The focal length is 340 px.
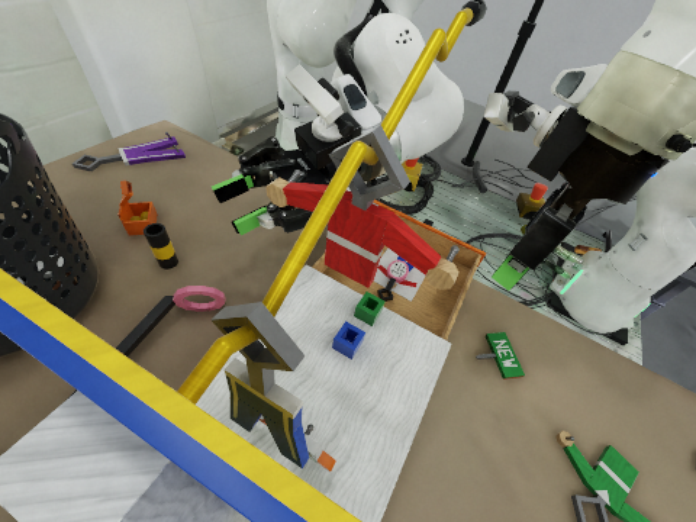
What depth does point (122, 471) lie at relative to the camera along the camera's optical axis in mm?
91

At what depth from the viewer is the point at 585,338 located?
521mm

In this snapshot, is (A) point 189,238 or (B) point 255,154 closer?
(B) point 255,154

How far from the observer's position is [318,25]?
0.617 m

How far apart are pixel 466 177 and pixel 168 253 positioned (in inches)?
34.59

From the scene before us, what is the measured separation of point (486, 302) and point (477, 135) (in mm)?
690

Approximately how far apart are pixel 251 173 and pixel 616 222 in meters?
1.115

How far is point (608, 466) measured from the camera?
0.392 meters

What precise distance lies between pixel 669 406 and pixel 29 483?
26.67 inches

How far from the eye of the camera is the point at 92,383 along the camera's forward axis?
0.199 ft

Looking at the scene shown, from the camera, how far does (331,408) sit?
362 millimetres

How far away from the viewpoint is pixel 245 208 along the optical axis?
0.623 meters

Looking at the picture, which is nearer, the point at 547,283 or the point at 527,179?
the point at 547,283

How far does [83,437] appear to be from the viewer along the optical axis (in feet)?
0.313

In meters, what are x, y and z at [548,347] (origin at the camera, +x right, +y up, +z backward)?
(0.312, -0.133, -0.503)

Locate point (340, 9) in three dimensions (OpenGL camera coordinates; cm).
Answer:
(-1.3, 47.2, -63.3)

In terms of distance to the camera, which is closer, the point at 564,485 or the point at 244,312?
the point at 244,312
